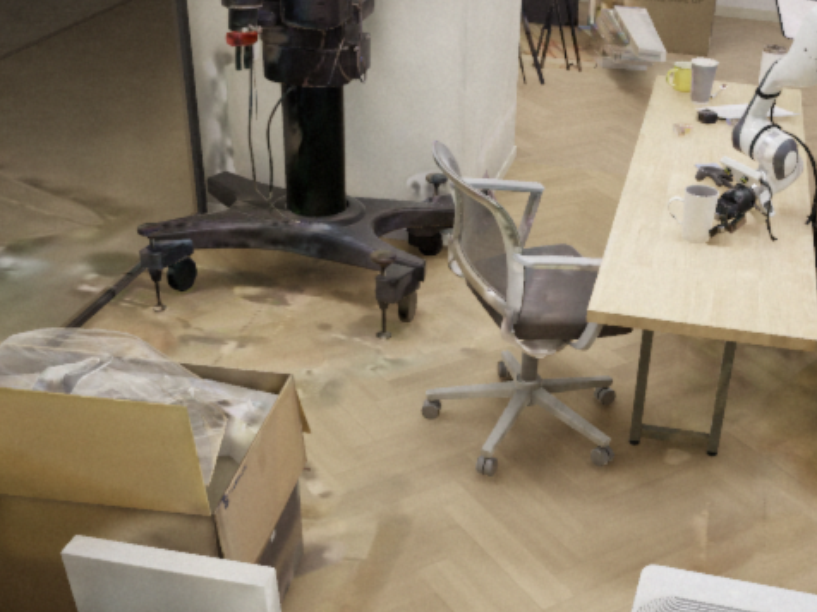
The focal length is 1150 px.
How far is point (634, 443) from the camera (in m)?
3.322
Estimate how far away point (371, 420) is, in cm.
335.4
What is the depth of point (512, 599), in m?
2.735
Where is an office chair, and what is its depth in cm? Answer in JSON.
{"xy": [488, 240], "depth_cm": 291.4}
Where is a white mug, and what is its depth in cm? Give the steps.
Pixel: (699, 220)
Opposite edges: (684, 239), (696, 185)
Size in pixels = sqrt((696 - 684)^2 + (239 - 185)^2) = 55 px
Actual size ≈ 13.9 cm
Distance from the camera = focal length * actual size / size in pixels = 1150 * 13.9 / 55 = 290.6 cm
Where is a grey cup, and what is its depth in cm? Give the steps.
Pixel: (708, 66)
Opposite edges: (702, 104), (704, 58)
Size in pixels = sqrt((704 - 702)^2 + (104 - 58)^2) = 46 px
Actual size ≈ 15.6 cm
Distance from the camera = focal length * actual size / size in pixels = 1150 * 15.6 / 46 = 390.0 cm
